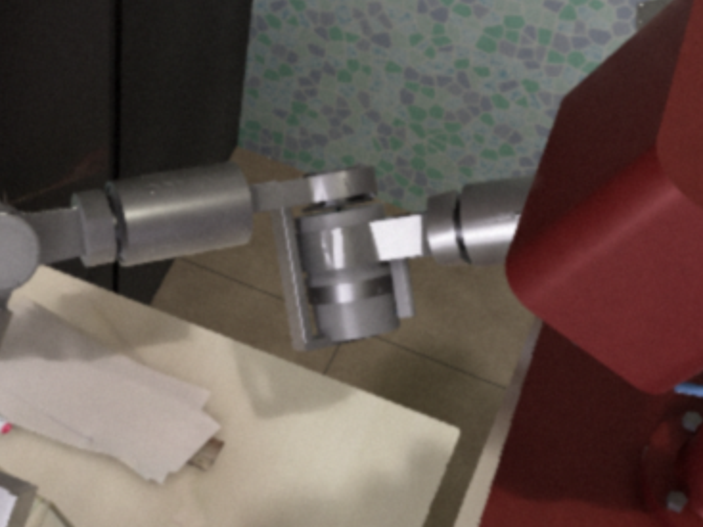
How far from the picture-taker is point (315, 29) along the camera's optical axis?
2157 millimetres

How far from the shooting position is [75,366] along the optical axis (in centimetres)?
112.6

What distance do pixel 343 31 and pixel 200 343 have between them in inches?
42.34

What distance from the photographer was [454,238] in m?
0.902

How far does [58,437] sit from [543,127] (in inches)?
48.84

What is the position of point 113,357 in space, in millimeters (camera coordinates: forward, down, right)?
(1143, 83, -209)

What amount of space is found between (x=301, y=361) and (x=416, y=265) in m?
0.302

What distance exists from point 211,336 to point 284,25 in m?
1.100

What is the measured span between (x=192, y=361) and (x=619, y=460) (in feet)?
2.250

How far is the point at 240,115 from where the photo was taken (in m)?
2.354

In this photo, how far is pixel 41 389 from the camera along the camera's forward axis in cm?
110.2

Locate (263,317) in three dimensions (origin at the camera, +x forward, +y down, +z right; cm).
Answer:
(215.2, 8.9, -14.6)

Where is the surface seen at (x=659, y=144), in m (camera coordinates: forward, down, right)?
(0.357, -0.032, 0.083)

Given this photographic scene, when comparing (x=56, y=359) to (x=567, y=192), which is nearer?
(x=567, y=192)

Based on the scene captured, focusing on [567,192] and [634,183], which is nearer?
[634,183]

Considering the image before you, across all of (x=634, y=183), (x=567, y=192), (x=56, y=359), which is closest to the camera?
(x=634, y=183)

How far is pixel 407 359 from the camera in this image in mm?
2138

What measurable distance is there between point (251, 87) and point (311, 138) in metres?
0.141

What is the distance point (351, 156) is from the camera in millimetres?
2322

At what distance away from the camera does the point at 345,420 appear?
113.8 centimetres

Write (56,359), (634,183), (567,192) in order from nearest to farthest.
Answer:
(634,183) → (567,192) → (56,359)

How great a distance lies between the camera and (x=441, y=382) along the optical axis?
2.117m
